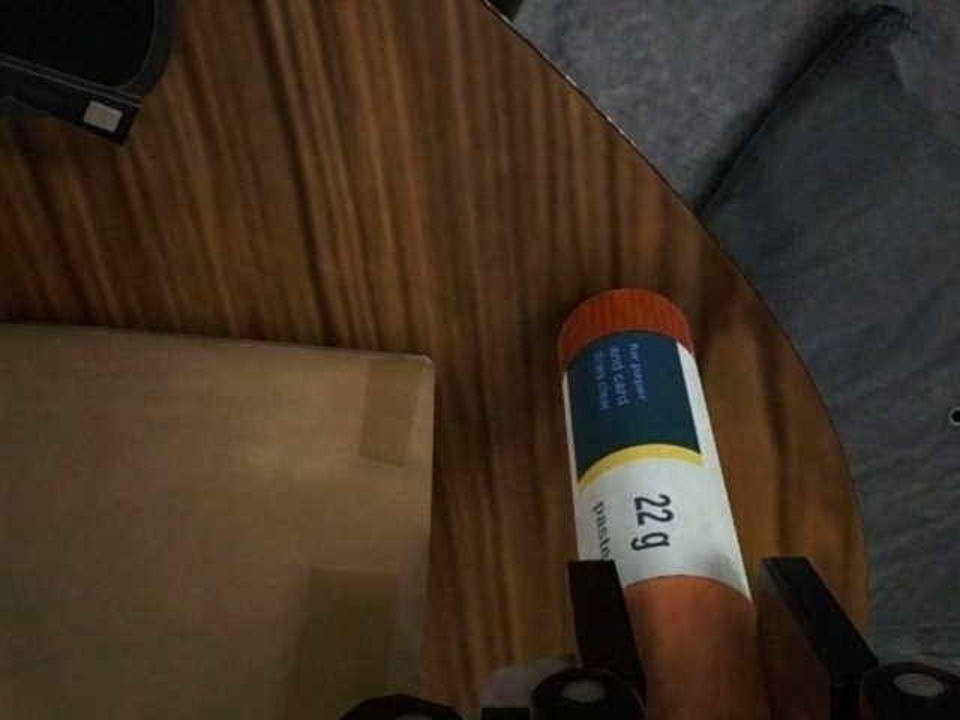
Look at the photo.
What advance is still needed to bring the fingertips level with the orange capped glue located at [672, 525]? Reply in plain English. Along the gripper's pointing direction, the orange capped glue located at [672, 525] lies ahead of the fingertips by 1.4 centimeters.
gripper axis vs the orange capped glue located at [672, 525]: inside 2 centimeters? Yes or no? yes
